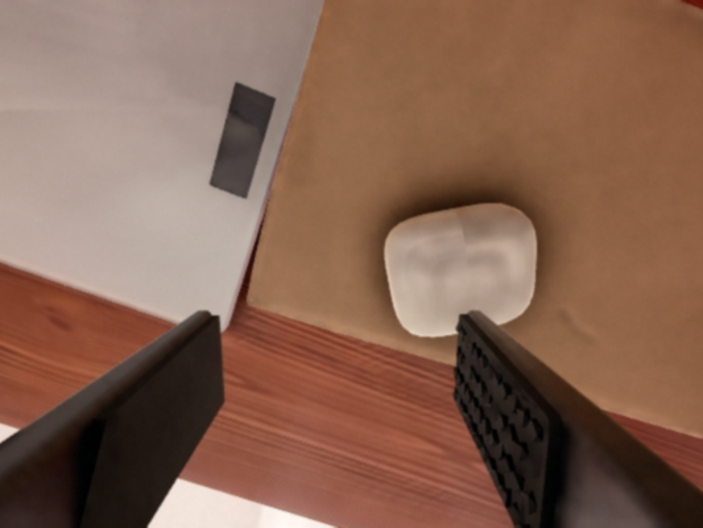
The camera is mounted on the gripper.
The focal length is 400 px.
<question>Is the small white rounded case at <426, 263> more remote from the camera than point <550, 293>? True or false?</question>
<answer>false</answer>
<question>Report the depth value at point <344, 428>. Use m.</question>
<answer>0.334 m</answer>
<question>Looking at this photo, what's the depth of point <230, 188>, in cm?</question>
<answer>24.1 cm</answer>
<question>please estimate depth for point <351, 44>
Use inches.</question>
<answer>4.9 in</answer>
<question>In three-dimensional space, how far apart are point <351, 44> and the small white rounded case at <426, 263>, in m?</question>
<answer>0.072 m</answer>
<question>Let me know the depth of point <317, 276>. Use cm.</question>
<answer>15.6 cm</answer>
